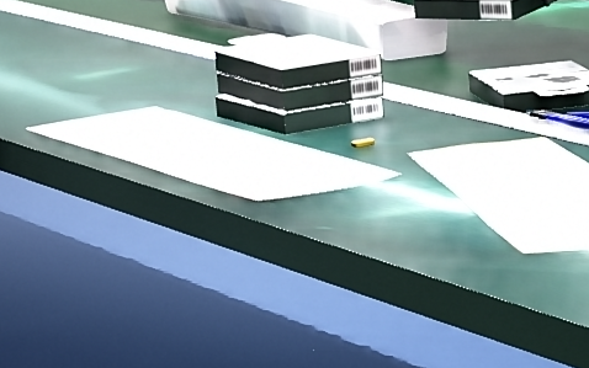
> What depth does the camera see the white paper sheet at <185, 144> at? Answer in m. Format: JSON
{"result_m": 2.72}
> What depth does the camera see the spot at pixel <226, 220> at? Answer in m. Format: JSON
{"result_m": 2.45}
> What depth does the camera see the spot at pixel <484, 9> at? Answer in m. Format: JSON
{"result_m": 2.76}
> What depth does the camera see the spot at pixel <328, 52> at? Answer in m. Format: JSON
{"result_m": 2.79}
